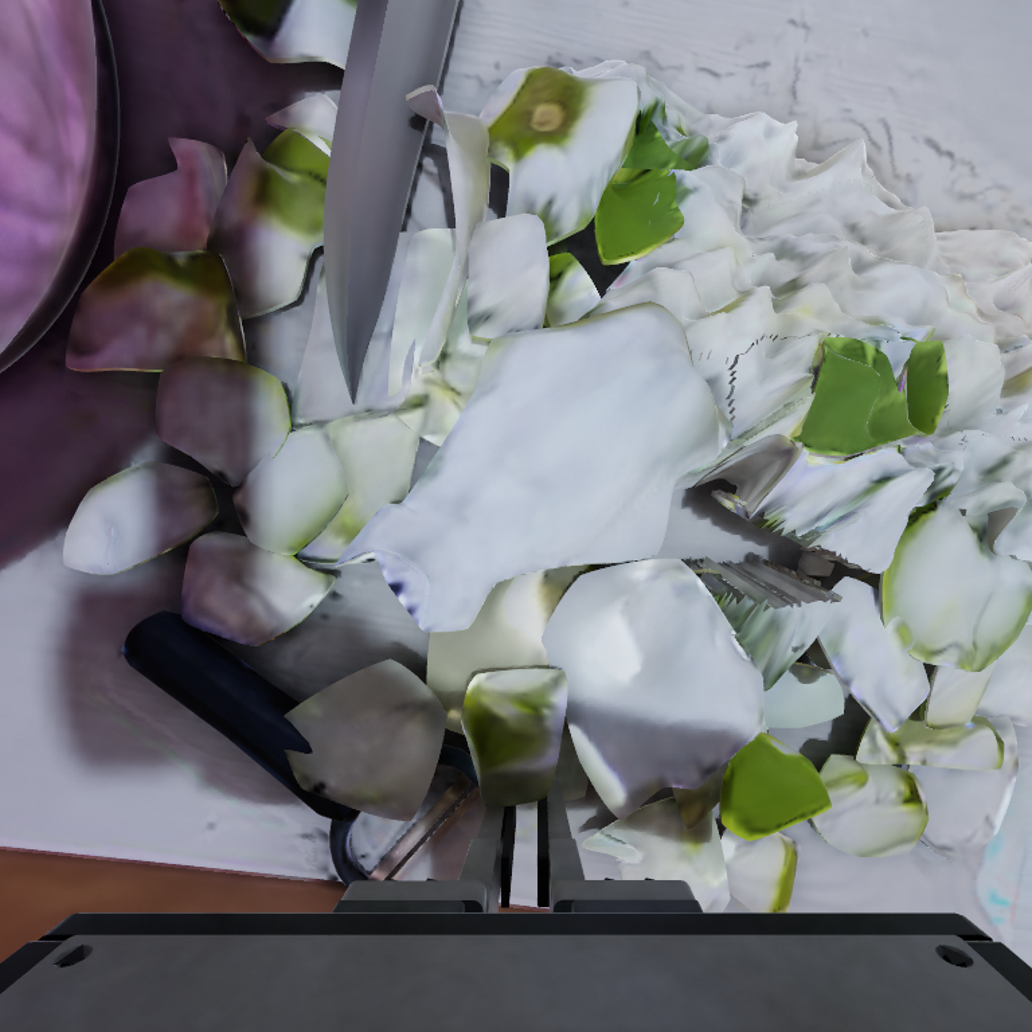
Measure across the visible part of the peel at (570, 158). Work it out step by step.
True span ≈ 3.7 cm
Opposite edges: (487, 146), (620, 166)
Span in pixels = √((620 - 487)² + (166 - 146)²) = 134 px
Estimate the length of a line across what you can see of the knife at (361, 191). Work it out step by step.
True span ≈ 2.6 cm
Opposite edges: (326, 183), (408, 202)
Span in pixels = √((408 - 326)² + (202 - 183)²) = 84 px
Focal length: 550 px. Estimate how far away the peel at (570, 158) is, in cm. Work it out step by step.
Distance from the camera = focal length × true span / span in pixels = 550 × 3.7 / 134 = 15.2 cm
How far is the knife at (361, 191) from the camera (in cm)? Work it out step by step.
Distance from the camera = focal length × true span / span in pixels = 550 × 2.6 / 84 = 17.0 cm
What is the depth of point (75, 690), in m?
0.203
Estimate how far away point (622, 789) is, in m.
0.163
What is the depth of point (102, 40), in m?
0.168
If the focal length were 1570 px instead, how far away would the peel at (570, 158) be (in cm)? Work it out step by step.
Distance from the camera = focal length × true span / span in pixels = 1570 × 3.7 / 134 = 43.4 cm
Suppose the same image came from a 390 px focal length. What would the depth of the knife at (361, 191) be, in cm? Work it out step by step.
Distance from the camera = focal length × true span / span in pixels = 390 × 2.6 / 84 = 12.1 cm
